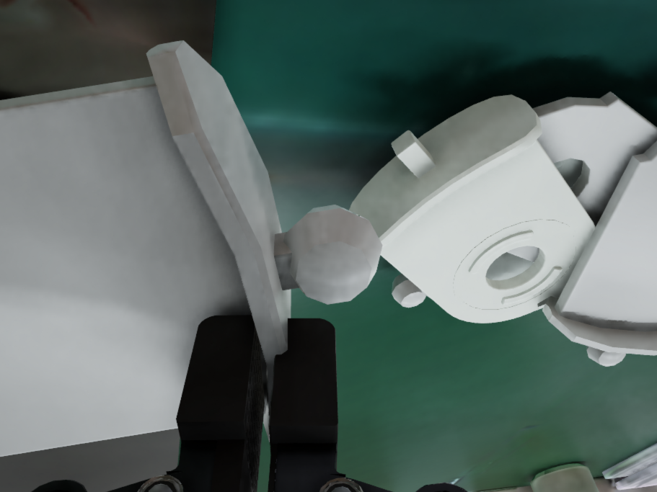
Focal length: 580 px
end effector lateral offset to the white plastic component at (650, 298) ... 0.119 metres right
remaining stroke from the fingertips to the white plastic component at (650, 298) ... 0.091 metres
